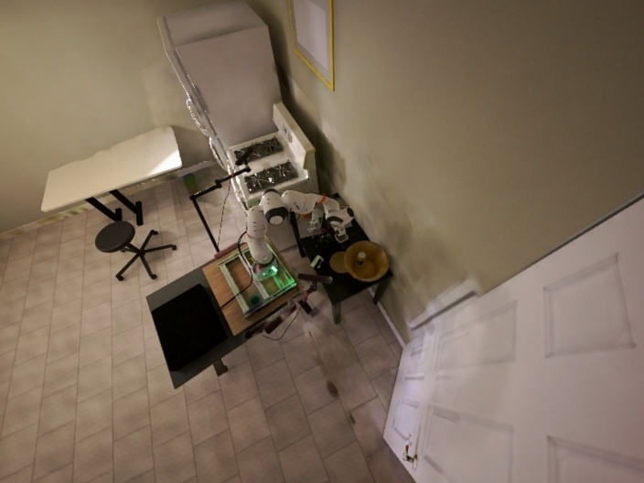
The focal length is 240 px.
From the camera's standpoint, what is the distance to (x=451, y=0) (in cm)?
65.6

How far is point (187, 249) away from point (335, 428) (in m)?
2.427

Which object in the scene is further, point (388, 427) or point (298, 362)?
point (298, 362)

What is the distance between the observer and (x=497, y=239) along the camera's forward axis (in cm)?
79.5

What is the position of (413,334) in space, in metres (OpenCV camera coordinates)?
(0.699, 0.719, 1.786)

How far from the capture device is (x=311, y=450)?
1776 mm

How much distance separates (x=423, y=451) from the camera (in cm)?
102.4

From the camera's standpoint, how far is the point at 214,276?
1.806 m

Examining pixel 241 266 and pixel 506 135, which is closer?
pixel 506 135

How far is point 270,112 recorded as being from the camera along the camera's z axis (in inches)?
89.58

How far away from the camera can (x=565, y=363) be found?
0.491 metres

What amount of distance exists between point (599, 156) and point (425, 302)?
1.075 m

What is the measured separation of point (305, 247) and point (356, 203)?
0.525 metres

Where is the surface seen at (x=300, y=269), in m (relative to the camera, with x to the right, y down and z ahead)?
(-0.245, 0.320, 2.601)

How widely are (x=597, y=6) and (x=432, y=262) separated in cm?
93.4

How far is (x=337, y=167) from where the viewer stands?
6.391 ft

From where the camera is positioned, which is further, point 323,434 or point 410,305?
point 323,434
